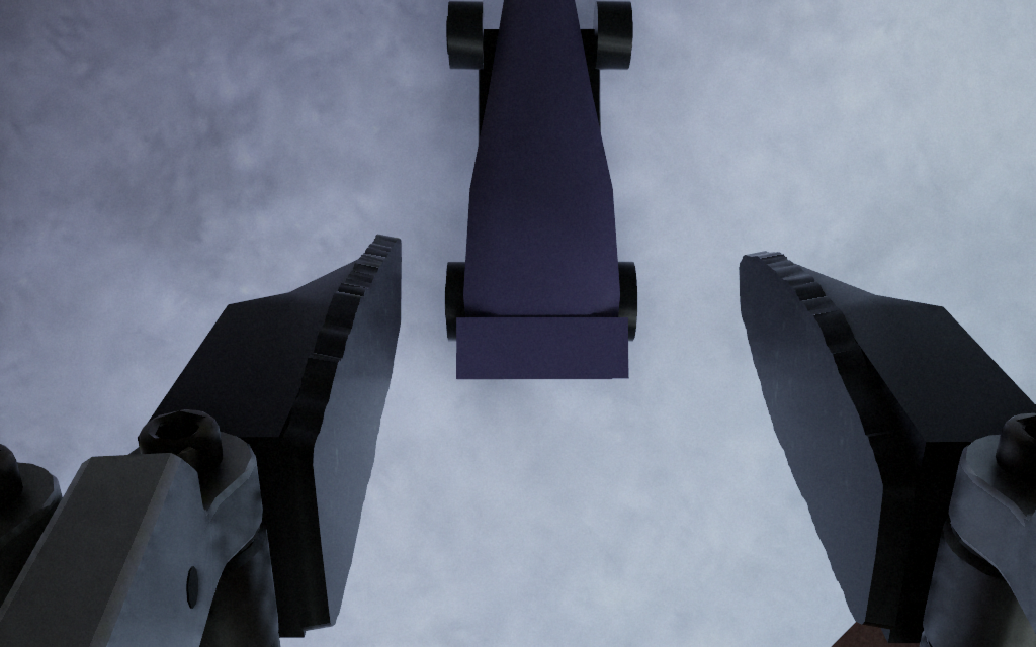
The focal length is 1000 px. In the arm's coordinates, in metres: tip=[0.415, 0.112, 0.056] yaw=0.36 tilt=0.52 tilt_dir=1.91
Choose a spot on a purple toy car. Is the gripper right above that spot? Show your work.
Purple toy car: at (529, 221)
Spot straight below the gripper: (560, 294)
Gap right in the picture ≈ -0.005 m
Gap up in the picture ≈ 0.013 m
Picture right, in the arm's axes = (cos(yaw), sin(yaw)) = (cos(0.36), sin(0.36)) = (0.936, 0.352)
Picture up, in the arm's axes = (-sin(yaw), cos(yaw)) = (-0.352, 0.936)
Move = gap right × picture right + gap up × picture up = -0.005 × (0.936, 0.352) + 0.013 × (-0.352, 0.936) = (-0.009, 0.010) m
Goal = tip + move = (0.415, 0.112) + (-0.009, 0.010) = (0.406, 0.122) m
Distance to move = √((-0.009)² + 0.010²) = 0.013 m
Lined up (within 0.02 m)? 0.013 < 0.02, so yes
